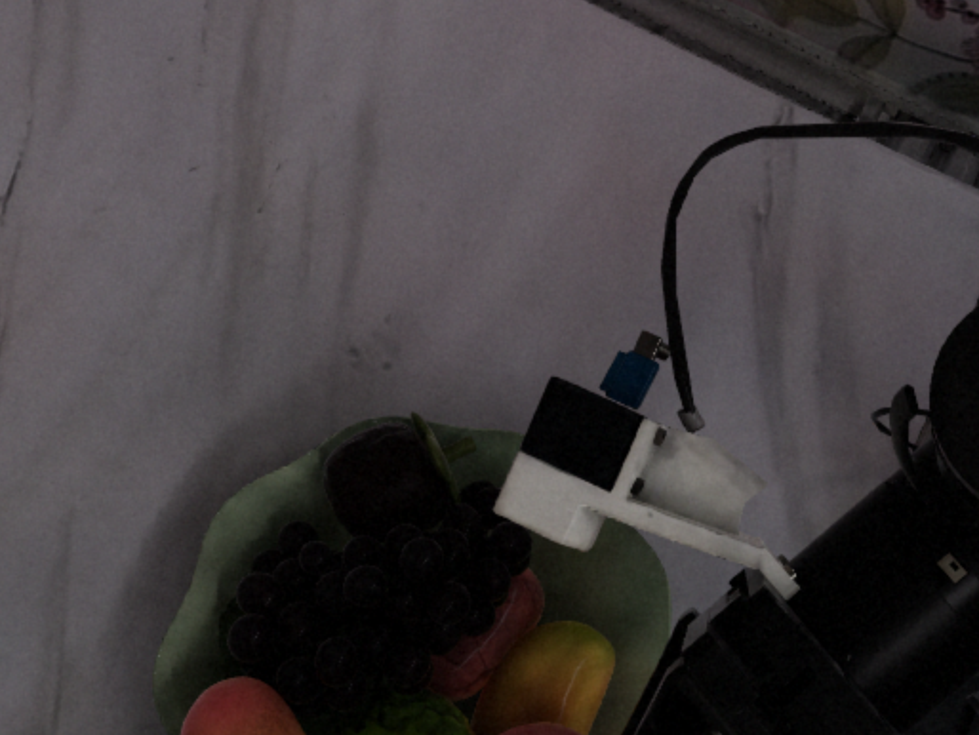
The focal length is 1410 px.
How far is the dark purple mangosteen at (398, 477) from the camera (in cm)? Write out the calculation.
Physical span: about 7.0 cm
Endpoints: (329, 504), (475, 449)
Apparent span = sqrt((475 - 329)^2 + (504 - 449)^2) = 156 px
Depth = focal length * physical span / apparent span = 1410 * 7.0 / 156 = 63.3 cm
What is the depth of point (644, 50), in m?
0.833
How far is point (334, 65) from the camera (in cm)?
81.0
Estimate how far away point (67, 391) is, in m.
0.711
